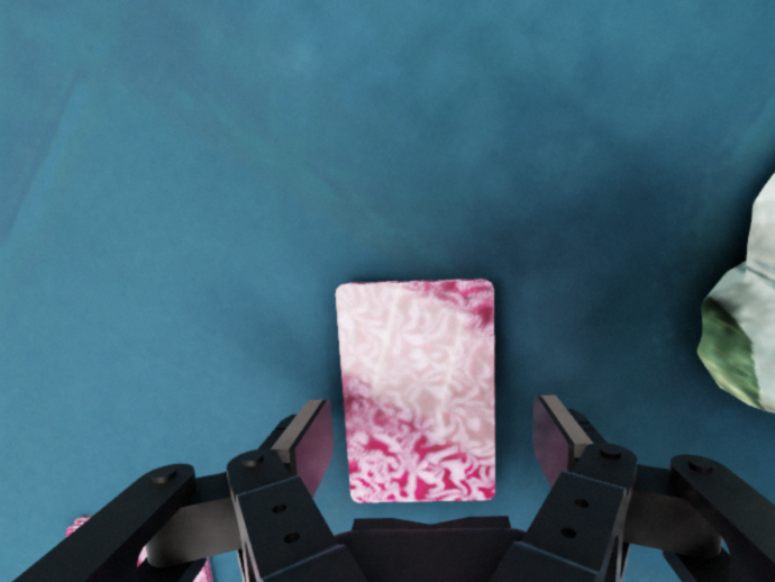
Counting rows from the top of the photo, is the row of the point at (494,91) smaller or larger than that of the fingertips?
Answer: Smaller
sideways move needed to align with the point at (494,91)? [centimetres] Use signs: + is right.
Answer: 2.2
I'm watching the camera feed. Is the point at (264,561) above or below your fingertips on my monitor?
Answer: Below
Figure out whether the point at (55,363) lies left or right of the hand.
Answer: left
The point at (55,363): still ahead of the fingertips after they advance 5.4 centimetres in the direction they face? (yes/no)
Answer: No
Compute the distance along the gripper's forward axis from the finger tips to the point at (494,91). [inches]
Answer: 0.8
